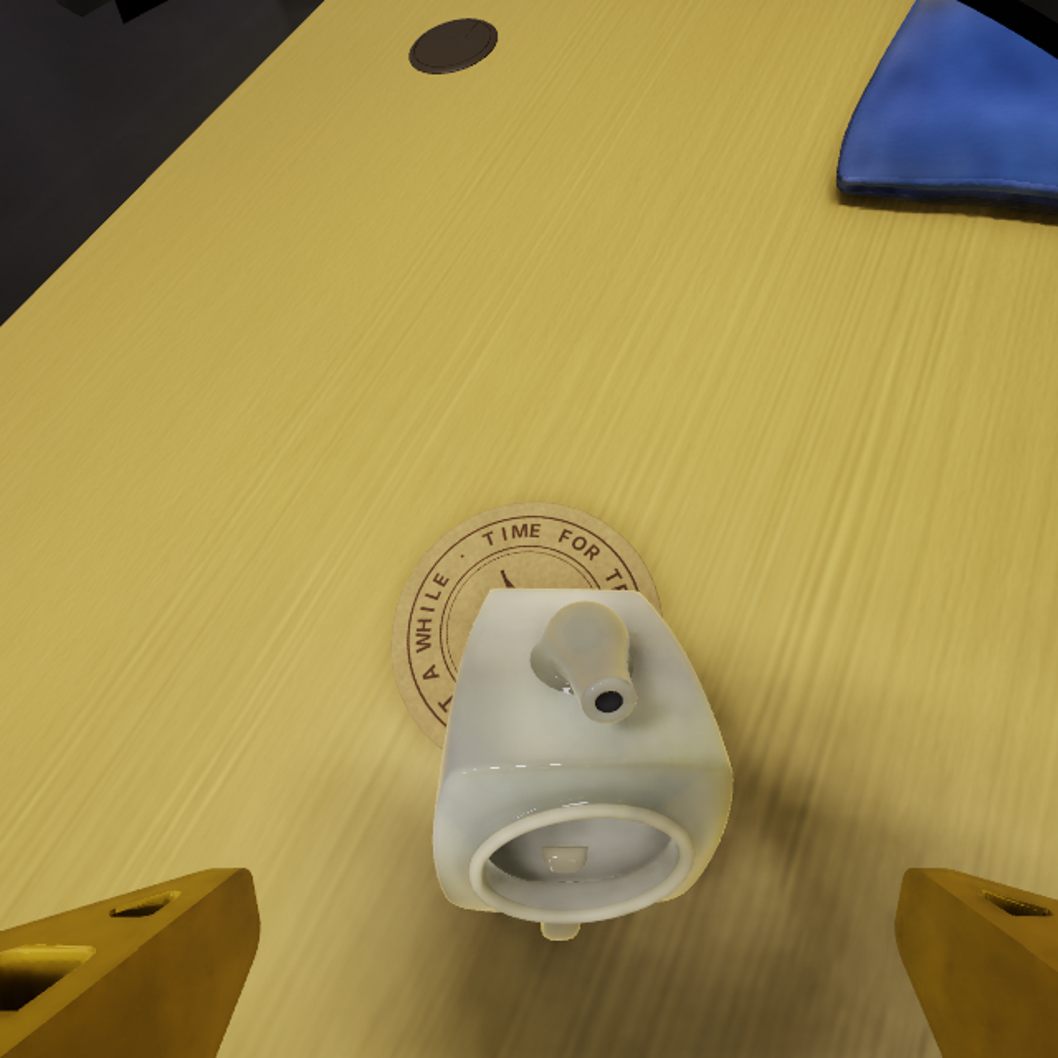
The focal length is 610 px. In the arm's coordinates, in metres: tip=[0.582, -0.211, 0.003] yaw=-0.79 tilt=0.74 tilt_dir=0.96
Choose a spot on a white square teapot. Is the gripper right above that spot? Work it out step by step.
White square teapot: at (589, 743)
Spot straight below the gripper: (619, 867)
Offset right in the image ≈ -0.002 m
Offset up in the image ≈ 0.024 m
Image right, in the arm's axes = (cos(yaw), sin(yaw)) = (cos(-0.79), sin(-0.79)) = (0.704, -0.710)
Image up, in the arm's axes = (-sin(yaw), cos(yaw)) = (0.710, 0.704)
Move = offset right × image right + offset up × image up = -0.002 × (0.704, -0.710) + 0.024 × (0.710, 0.704) = (0.016, 0.018) m
Goal = tip + move = (0.582, -0.211) + (0.016, 0.018) = (0.598, -0.193) m
Distance to move = √(0.016² + 0.018²) = 0.024 m
Lined up (within 0.02 m)? 0.024 ≥ 0.02, so no
